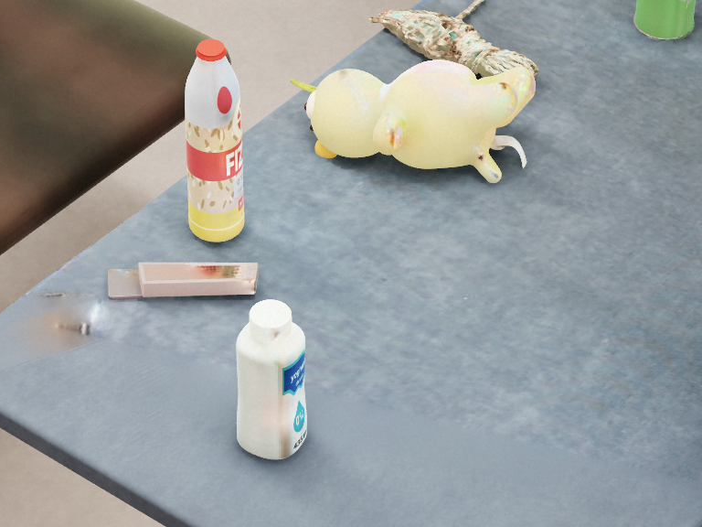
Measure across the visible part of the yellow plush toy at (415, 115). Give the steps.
Physical size ≈ 21.0 cm
Endpoints: (304, 106), (506, 124)
Size in the image = sqrt((506 - 304)^2 + (124 - 106)^2) = 203 px
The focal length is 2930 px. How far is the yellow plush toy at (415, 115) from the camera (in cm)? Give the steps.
Distance = focal length * physical size / size in the image = 2930 * 21.0 / 203 = 303.1 cm
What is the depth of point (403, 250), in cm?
295.8
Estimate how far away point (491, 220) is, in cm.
299.1
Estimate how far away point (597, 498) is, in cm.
270.3
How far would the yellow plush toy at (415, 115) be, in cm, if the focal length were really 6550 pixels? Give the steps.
Distance = focal length * physical size / size in the image = 6550 * 21.0 / 203 = 677.6 cm
